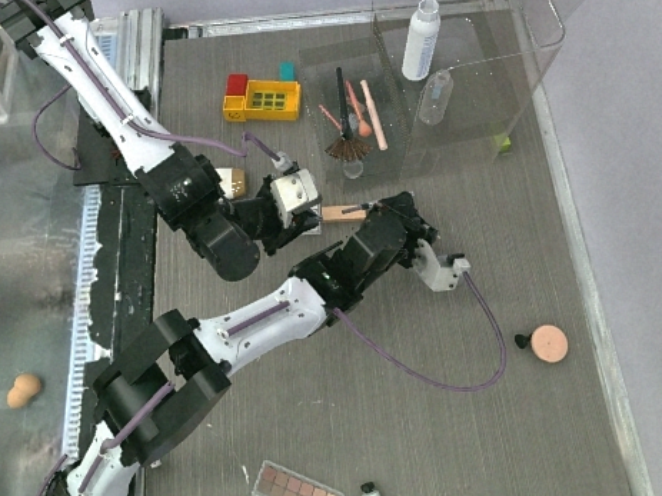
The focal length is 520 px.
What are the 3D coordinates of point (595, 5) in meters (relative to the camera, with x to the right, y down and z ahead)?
(0.405, -0.374, 0.815)

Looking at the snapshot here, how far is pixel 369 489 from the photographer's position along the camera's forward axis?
758 millimetres

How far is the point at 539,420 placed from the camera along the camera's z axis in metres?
0.808

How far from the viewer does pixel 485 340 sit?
0.845 metres

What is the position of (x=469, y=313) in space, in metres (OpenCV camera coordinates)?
(0.221, 0.104, 0.858)

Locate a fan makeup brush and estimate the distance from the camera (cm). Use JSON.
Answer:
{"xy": [353, 146], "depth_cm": 87.4}

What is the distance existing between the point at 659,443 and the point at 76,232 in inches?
38.27

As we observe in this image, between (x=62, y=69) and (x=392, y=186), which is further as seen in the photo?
(x=392, y=186)

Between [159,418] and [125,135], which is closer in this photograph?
[159,418]

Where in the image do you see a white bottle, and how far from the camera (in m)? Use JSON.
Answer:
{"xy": [425, 40], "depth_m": 0.770}

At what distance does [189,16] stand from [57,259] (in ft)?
1.931

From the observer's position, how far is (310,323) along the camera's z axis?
60.8 cm

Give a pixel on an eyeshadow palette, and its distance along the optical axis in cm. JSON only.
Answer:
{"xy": [296, 492], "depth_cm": 76.9}

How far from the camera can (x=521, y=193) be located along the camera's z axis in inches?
36.24

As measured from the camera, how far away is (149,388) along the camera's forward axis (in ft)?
1.608

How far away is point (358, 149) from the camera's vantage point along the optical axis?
0.871 meters

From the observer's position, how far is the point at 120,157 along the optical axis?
933 mm

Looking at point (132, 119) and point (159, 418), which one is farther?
point (132, 119)

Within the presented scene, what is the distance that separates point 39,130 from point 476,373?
906 millimetres

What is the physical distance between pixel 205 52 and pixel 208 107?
13.2 centimetres
